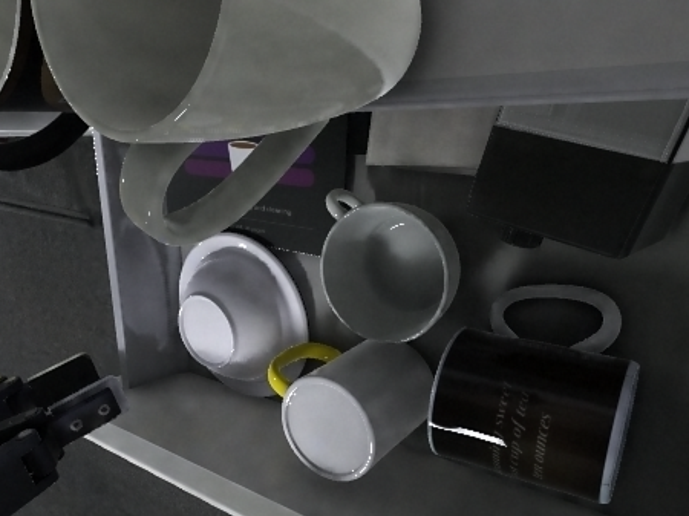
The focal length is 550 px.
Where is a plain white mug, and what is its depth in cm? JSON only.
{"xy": [305, 25], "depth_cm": 11.9}
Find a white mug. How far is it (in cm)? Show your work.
Location: (331, 400)
Opposite edges: (349, 349), (355, 479)
Apparent size = √((355 - 349)² + (479 - 349)²) = 130 px
Actual size ≈ 9.7 cm
Distance = focal length × actual size / apparent size = 550 × 9.7 / 130 = 41.0 cm
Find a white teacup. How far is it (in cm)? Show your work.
Location: (371, 267)
Opposite edges: (321, 256), (457, 288)
Apparent size = √((457 - 321)² + (288 - 256)²) = 140 px
Actual size ≈ 9.9 cm
Distance = focal length × actual size / apparent size = 550 × 9.9 / 140 = 38.9 cm
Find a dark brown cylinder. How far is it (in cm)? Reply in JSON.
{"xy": [573, 420], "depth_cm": 29.7}
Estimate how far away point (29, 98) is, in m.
0.192
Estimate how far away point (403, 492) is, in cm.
40.7
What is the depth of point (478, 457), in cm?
33.7
